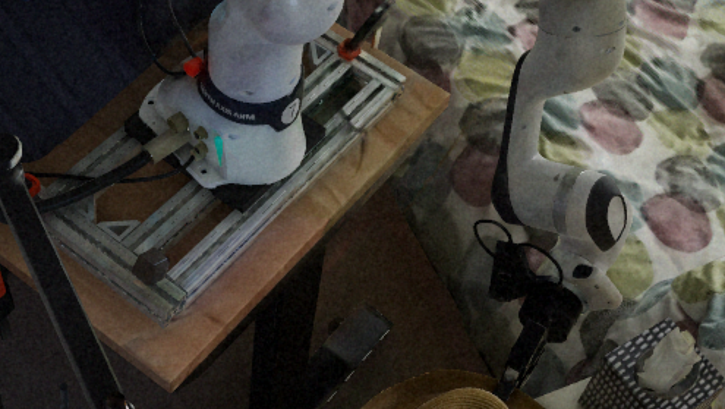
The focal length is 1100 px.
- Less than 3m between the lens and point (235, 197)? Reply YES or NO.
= YES
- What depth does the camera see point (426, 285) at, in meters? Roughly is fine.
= 2.4
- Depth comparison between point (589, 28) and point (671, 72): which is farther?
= point (671, 72)
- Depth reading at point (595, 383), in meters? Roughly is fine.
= 1.4
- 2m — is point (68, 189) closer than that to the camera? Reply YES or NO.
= YES
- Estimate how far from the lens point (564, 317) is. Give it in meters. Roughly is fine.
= 1.5
